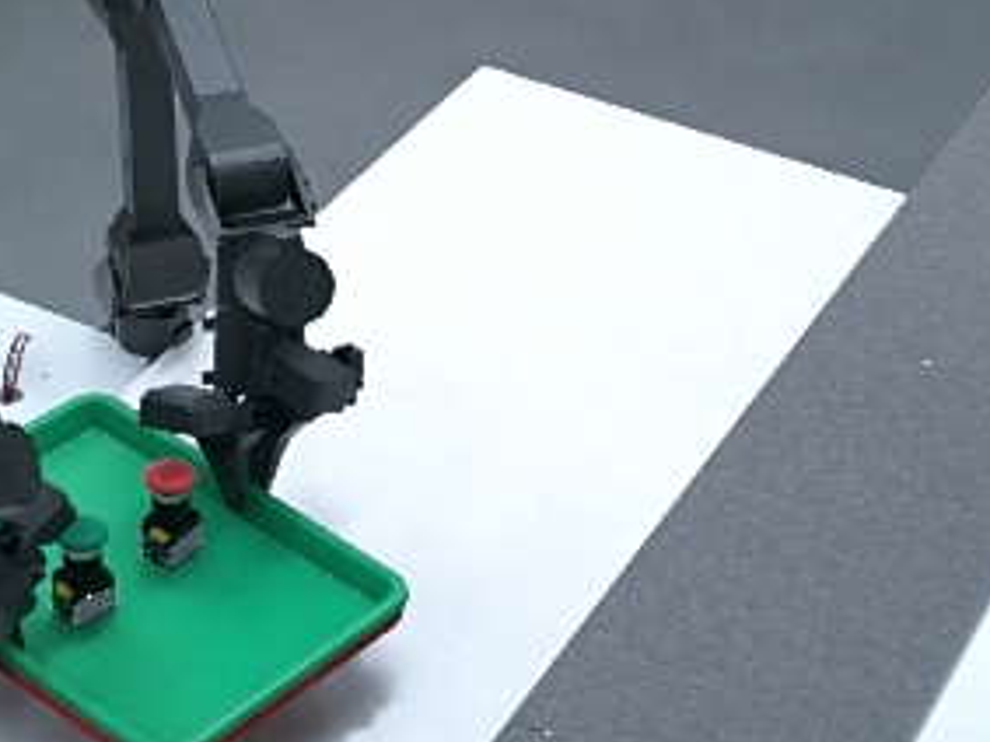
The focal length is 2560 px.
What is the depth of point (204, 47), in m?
1.911
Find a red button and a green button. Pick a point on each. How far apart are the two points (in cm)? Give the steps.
Red button: at (169, 481), depth: about 183.1 cm
Green button: at (85, 600), depth: about 179.9 cm
Difference across the image: about 9.9 cm
Depth difference = 183.1 - 179.9 = 3.2 cm
Total distance = sqrt(difference across the image^2 + depth difference^2) = sqrt(9.9^2 + 3.2^2) = 10.4 cm
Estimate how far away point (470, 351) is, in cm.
224.2
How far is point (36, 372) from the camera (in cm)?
217.9
